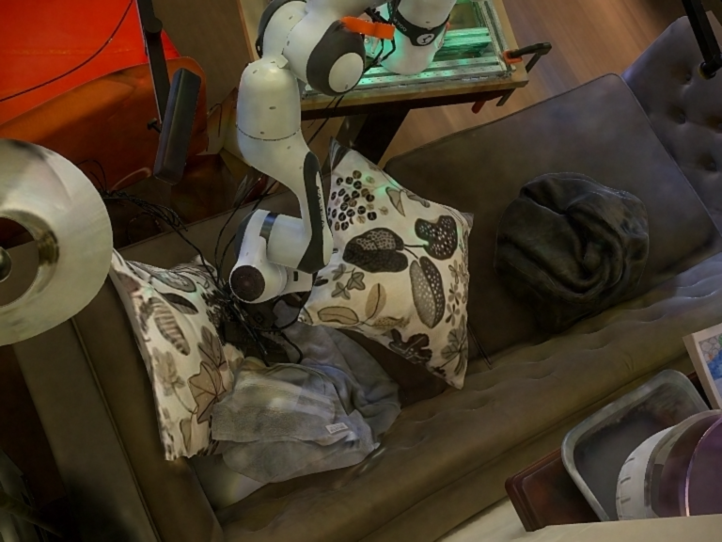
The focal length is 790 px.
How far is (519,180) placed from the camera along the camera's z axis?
2.100m

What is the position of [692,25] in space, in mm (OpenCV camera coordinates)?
(643, -475, 1539)

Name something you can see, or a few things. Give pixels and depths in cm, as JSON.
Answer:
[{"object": "patterned pillow", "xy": [374, 269], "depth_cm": 162.9}, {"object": "crumpled grey cloth", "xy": [274, 446], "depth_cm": 153.0}, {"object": "dark blanket", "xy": [569, 276], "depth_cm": 185.9}]

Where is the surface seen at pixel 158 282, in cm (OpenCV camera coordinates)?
(-39.5, 2.3, 154.5)

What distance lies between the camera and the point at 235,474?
5.454 ft

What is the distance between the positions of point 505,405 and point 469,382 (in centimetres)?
23.9

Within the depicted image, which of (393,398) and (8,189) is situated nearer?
(8,189)

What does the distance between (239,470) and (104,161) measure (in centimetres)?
76.0

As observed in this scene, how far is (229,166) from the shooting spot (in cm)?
241.0

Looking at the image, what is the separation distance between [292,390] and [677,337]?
0.839 m

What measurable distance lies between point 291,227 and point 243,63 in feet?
3.989

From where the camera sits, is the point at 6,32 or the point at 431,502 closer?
the point at 431,502

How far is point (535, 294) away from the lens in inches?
75.17

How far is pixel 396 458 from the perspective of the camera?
1.519 m

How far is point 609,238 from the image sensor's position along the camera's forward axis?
1.860 meters

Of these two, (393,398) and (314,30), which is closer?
(314,30)

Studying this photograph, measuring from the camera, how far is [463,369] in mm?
1770

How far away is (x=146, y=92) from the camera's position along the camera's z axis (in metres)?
1.669
